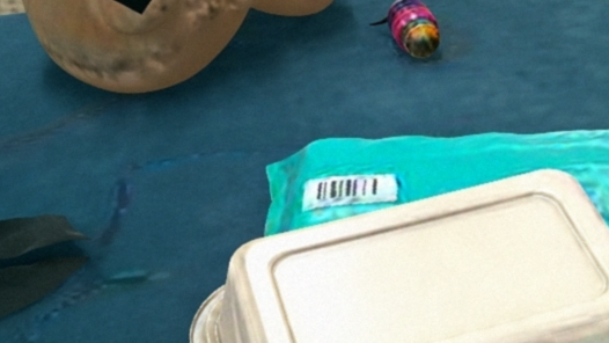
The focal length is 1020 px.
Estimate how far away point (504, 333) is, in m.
0.36
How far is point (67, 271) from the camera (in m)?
0.49
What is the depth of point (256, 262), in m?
0.39
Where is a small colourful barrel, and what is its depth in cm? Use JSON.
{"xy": [423, 38], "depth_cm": 65.4}
